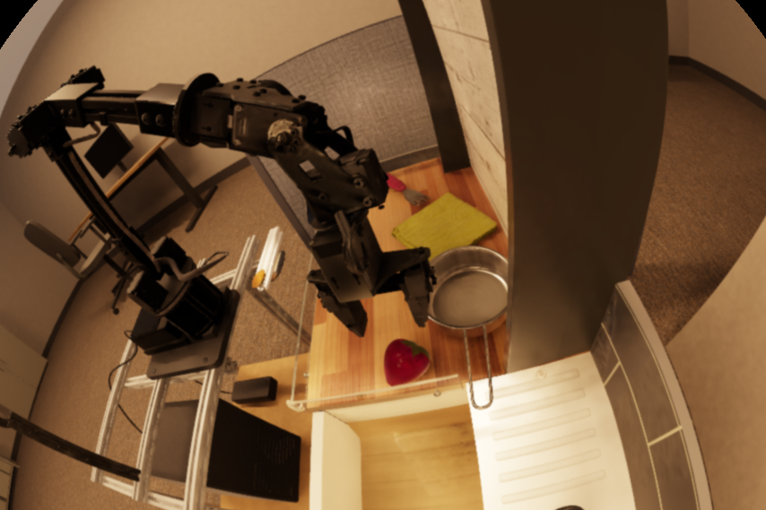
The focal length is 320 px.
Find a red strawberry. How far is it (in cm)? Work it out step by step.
Pixel: (400, 370)
Opposite edges: (384, 362), (429, 362)
Size in the image = 429 - 384 = 45 px
Physical size ≈ 3.9 cm
Depth = focal length * physical size / size in the image = 320 * 3.9 / 45 = 27.7 cm
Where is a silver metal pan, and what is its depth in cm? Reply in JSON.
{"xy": [465, 276], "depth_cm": 33.3}
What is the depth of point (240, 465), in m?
0.474
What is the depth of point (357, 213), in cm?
19.1
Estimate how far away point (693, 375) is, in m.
0.506
